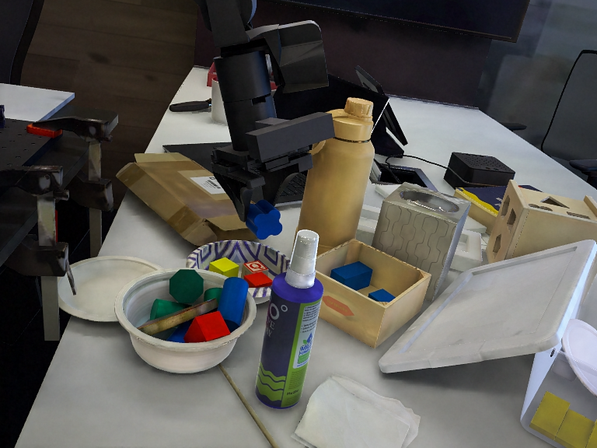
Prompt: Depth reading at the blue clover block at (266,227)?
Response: Approximately 676 millimeters.

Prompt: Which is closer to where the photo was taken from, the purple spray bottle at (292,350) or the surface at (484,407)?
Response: The nearer one is the purple spray bottle at (292,350).

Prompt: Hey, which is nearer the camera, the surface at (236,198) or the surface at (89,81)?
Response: The surface at (236,198) is nearer the lens.

